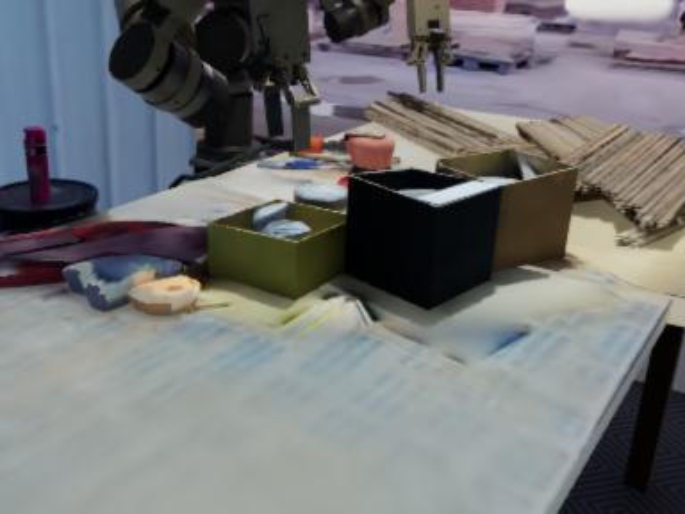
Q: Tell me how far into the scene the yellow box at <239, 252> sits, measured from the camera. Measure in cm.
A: approximately 93.0 centimeters
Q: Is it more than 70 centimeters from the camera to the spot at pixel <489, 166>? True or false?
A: true
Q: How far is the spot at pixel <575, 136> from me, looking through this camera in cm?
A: approximately 152.4 centimeters
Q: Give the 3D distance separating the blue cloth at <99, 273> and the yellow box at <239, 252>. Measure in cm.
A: approximately 16.2 centimeters
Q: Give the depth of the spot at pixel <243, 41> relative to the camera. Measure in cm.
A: approximately 150.0 centimeters
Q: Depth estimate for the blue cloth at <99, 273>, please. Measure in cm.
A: approximately 86.3 centimeters
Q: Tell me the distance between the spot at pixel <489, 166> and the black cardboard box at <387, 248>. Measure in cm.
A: approximately 26.2 centimeters
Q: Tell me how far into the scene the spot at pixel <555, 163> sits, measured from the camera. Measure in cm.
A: approximately 104.3 centimeters
